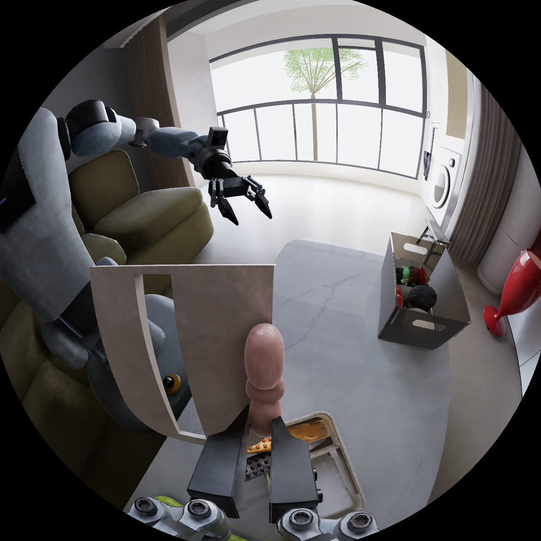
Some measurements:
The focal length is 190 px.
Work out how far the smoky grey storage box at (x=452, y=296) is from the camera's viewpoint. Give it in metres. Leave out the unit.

0.330

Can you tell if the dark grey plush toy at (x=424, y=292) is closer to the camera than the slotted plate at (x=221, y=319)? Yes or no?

no

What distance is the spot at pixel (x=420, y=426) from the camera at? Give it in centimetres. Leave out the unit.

22.5

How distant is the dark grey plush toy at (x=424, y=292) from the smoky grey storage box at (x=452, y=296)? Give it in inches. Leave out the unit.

3.2

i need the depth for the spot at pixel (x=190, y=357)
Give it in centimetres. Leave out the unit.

9.0

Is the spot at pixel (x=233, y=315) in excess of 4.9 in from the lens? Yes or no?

no

